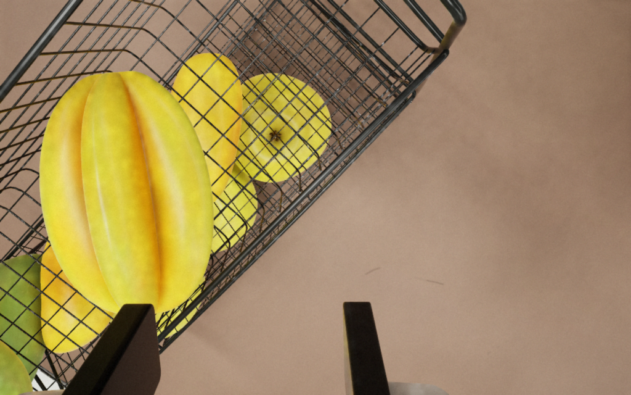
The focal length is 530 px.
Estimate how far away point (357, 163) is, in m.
0.63
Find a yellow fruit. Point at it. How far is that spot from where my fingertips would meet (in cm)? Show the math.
Where the fingertips would meet: at (250, 336), depth ≈ 13.2 cm
Yellow fruit: at (113, 199), depth ≈ 18.8 cm
Forward = object depth − fingertip depth = 18.8 − 13.2 = 5.6 cm
Right of the fingertips ≈ -5.6 cm
Down from the fingertips ≈ -3.4 cm
Straight-line distance = √(forward² + right² + down²) = √(5.6² + (-5.6)² + (-3.4)²) = 8.6 cm
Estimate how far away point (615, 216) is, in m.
0.67
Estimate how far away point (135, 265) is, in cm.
20.0
